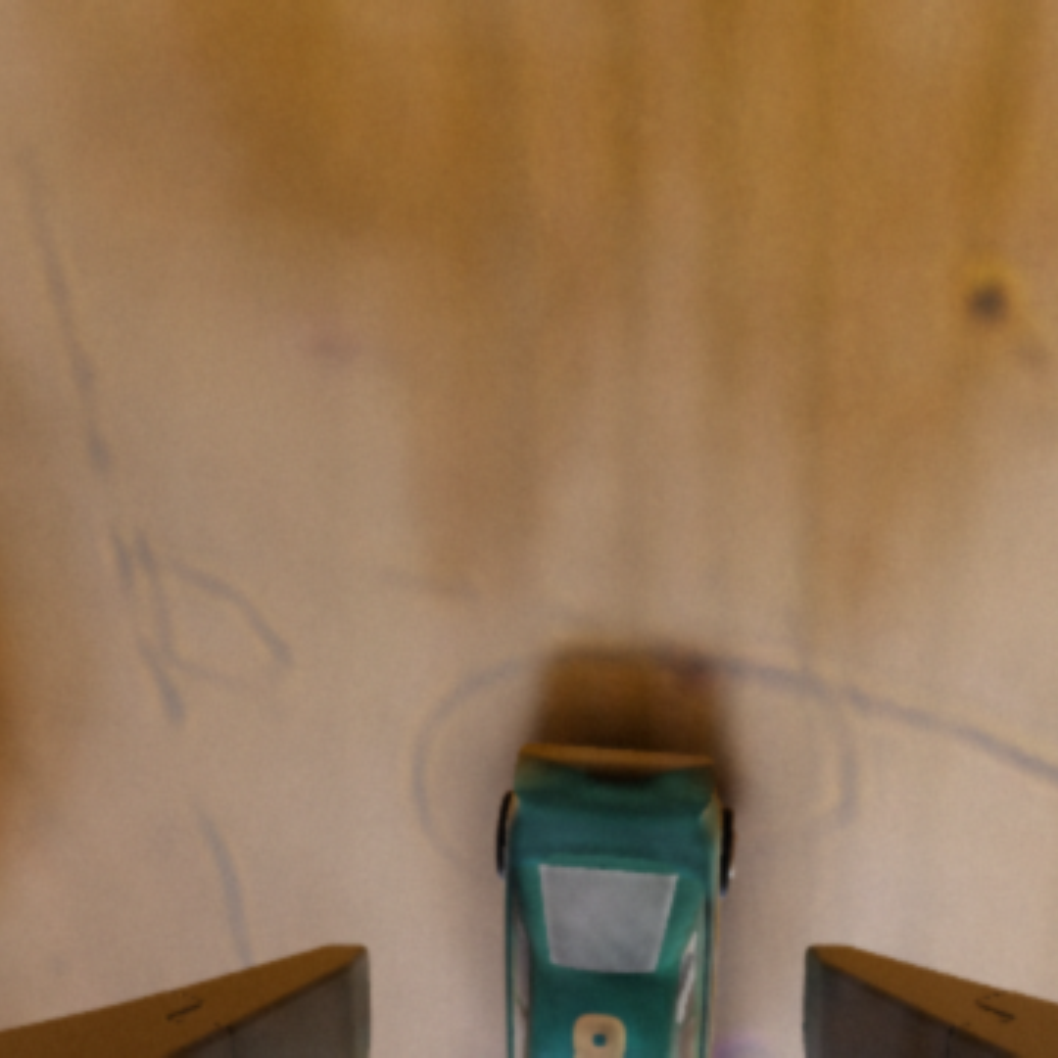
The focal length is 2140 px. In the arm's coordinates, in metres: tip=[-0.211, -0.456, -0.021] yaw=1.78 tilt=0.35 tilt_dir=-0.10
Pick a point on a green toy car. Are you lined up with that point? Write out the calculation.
Green toy car: pixel (659, 877)
Spot straight below the gripper: (602, 869)
Offset right in the image: about 0.006 m
Offset up in the image: about -0.001 m
Image right, in the arm's axes = (cos(yaw), sin(yaw)) = (cos(1.78), sin(1.78)) = (-0.208, 0.978)
Image up, in the arm's axes = (-sin(yaw), cos(yaw)) = (-0.978, -0.208)
Move = offset right * image right + offset up * image up = 0.006 * (-0.208, 0.978) + (-0.001) * (-0.978, -0.208) = (0.000, 0.006) m
Target = tip + move = (-0.211, -0.456) + (0.000, 0.006) = (-0.211, -0.450) m
Distance to move = sqrt(0.000^2 + 0.006^2) = 0.006 m
Lined up (within 0.02 m)? 0.006 < 0.02, so yes
